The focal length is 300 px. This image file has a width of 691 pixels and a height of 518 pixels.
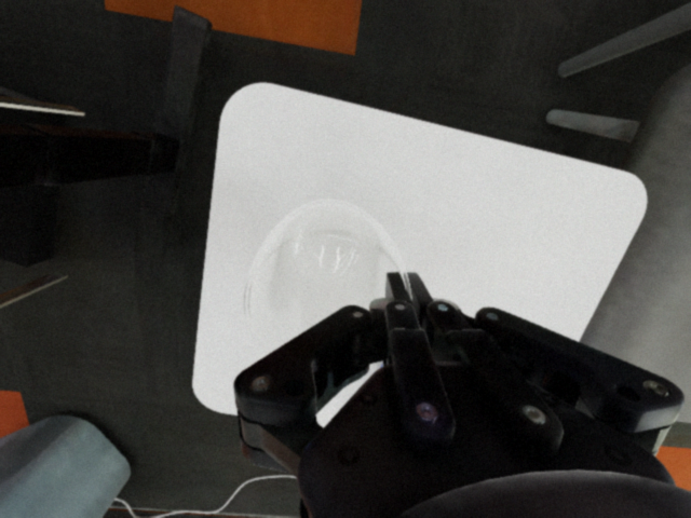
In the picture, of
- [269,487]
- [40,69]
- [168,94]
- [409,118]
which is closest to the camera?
[409,118]

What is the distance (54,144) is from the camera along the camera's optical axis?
427mm

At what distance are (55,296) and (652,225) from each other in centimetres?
154.4

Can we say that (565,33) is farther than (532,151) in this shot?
Yes

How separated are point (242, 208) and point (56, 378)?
1339 millimetres

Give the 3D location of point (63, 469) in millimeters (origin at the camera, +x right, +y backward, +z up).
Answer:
(-924, -993, -691)

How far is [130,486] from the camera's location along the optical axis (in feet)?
4.25

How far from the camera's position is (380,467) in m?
0.07

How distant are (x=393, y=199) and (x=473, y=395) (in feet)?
0.71

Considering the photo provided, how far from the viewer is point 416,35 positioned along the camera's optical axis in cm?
76.6

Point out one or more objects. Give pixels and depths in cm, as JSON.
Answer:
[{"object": "grey furniture leg", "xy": [671, 22], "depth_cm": 52.2}]

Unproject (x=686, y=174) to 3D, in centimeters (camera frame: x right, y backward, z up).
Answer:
(53.9, -48.0, 13.4)

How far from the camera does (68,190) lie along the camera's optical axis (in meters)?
0.87

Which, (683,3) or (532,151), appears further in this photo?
(683,3)

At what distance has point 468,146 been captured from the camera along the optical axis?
0.27 m

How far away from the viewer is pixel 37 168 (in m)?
0.42

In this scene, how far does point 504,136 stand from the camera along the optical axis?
0.85 metres

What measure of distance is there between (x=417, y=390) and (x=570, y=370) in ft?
0.19
